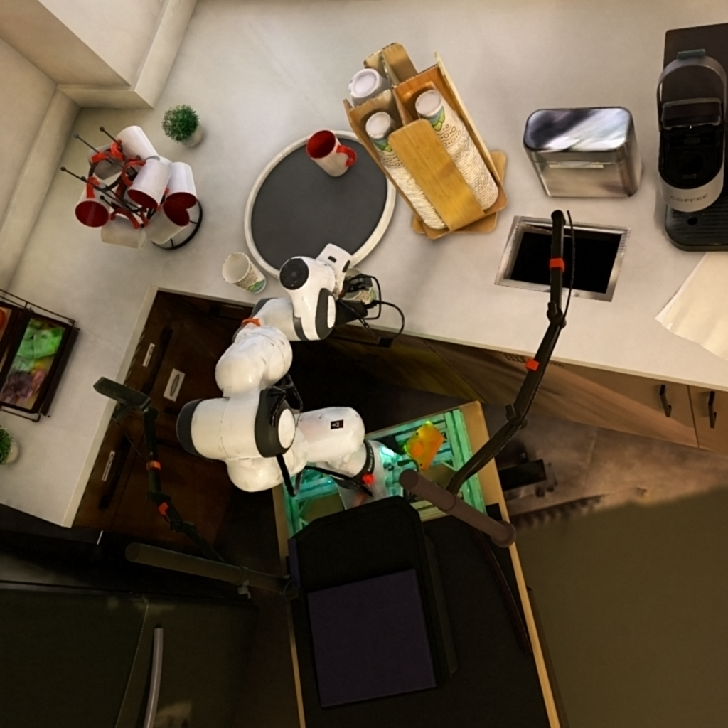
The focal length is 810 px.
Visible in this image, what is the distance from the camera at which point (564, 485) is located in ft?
8.617

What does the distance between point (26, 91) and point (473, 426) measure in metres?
1.848

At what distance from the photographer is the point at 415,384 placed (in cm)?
273.5

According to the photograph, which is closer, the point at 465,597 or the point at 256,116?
the point at 465,597

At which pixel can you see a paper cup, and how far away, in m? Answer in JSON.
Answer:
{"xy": [254, 279], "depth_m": 2.213}

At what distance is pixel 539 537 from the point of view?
2.609 m

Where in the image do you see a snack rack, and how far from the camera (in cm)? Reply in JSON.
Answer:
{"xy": [8, 362], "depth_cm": 234.1}

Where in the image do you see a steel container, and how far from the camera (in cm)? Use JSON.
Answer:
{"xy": [601, 163], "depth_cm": 178.8}

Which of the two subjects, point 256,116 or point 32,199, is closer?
point 256,116

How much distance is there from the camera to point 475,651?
6.034 ft

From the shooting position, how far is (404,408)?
293.7 centimetres

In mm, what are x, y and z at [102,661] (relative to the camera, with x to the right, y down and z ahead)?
(-693, 789, 2143)

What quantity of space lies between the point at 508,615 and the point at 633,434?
0.984 meters

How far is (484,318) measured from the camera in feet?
6.464

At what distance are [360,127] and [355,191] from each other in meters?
0.429

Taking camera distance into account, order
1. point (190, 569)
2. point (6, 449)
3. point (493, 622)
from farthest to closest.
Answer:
point (6, 449) > point (493, 622) > point (190, 569)

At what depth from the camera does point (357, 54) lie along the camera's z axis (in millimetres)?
2389

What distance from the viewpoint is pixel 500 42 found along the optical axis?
2196mm

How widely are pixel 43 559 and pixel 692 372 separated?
188.6 centimetres

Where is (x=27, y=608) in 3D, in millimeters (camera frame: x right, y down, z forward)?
(-792, 576, 1902)
